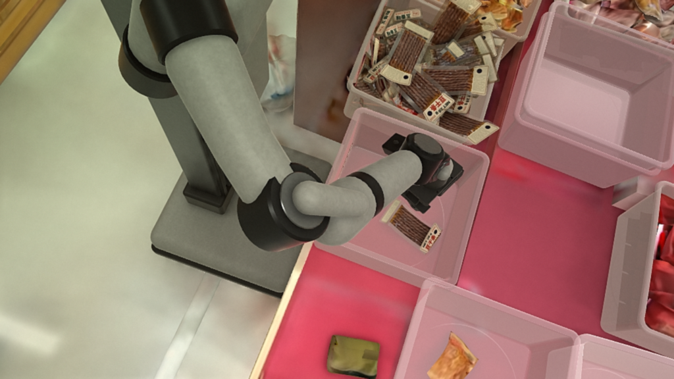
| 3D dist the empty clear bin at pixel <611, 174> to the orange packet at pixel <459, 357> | 0.485 metres. |
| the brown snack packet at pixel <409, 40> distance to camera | 1.079 metres. |
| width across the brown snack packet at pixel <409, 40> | 0.072 metres. |
